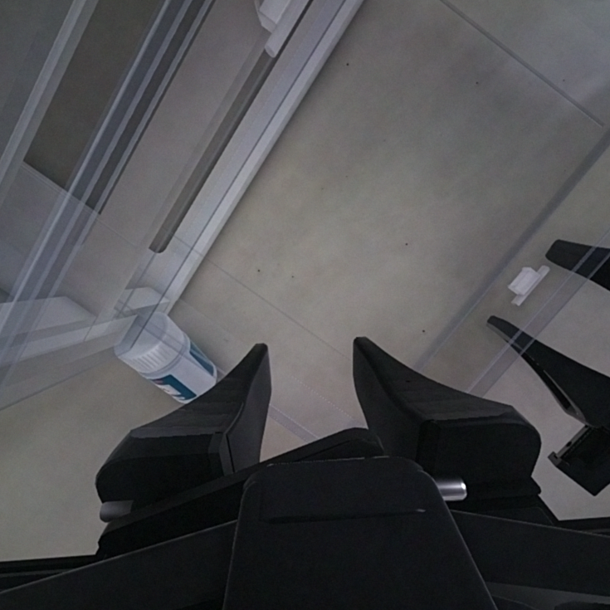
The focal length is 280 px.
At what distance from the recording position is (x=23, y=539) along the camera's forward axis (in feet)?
0.894

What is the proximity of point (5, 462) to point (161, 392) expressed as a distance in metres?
0.174

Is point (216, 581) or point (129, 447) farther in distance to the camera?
point (129, 447)

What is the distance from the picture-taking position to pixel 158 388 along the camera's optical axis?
24.3cm

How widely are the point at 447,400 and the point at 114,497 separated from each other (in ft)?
0.242

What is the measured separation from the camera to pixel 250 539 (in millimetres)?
24

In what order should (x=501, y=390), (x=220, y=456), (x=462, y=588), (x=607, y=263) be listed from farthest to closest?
(x=501, y=390) > (x=607, y=263) > (x=220, y=456) > (x=462, y=588)

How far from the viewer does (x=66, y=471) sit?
0.851ft

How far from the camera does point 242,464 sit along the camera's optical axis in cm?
6.6

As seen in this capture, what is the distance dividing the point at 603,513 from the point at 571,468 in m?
0.162

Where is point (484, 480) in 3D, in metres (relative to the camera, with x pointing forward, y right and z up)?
(0.059, 0.039, -0.038)

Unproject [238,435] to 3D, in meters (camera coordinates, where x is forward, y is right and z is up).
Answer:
(0.063, -0.015, -0.030)

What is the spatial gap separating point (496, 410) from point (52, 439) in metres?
0.352

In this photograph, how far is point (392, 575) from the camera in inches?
0.84

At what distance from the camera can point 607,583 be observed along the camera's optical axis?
0.034 metres

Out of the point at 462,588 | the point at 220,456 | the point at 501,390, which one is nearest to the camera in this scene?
the point at 462,588

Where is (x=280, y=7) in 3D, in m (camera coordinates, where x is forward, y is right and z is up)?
(0.099, -0.009, 0.103)

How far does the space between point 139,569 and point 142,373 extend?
168 millimetres

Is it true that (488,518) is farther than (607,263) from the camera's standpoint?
No

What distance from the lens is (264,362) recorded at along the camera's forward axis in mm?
108

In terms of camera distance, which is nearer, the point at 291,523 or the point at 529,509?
the point at 291,523

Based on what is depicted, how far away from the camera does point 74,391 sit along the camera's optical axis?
248mm

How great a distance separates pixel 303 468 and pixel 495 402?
5.4cm
